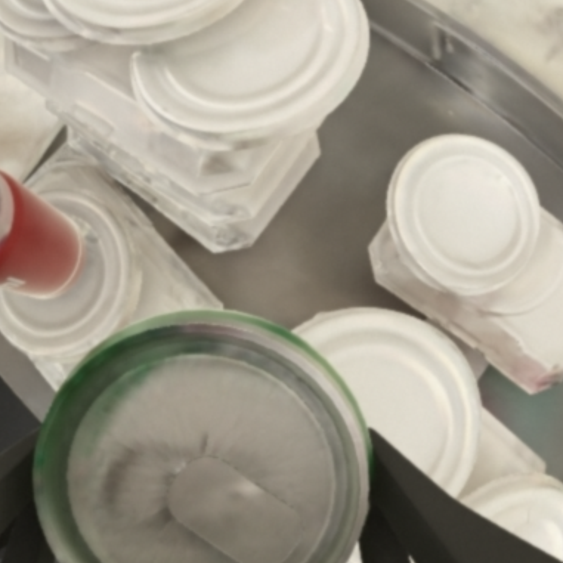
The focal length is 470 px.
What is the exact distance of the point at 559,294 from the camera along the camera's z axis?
383 millimetres

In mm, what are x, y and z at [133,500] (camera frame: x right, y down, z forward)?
(-23, 37, 70)

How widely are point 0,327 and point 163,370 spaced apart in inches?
12.25

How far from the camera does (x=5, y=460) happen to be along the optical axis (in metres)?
0.07

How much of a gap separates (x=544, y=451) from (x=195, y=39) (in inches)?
19.53

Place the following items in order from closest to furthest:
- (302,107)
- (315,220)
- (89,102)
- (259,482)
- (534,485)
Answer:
(259,482) → (302,107) → (534,485) → (89,102) → (315,220)

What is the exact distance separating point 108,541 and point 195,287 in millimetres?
333

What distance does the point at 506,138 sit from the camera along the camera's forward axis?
506mm

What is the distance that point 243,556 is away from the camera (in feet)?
0.23

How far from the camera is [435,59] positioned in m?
0.51

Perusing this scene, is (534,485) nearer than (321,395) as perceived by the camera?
No

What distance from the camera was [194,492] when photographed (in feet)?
0.23

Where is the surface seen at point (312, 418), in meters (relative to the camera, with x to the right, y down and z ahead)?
(0.005, 0.023, 0.077)

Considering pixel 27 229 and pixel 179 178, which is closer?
pixel 27 229

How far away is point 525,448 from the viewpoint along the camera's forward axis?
11.90 inches

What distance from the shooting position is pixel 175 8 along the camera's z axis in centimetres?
19.8

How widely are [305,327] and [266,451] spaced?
18.6cm

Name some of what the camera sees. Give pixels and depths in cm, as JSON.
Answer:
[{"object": "green can", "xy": [157, 504], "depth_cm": 7.1}]
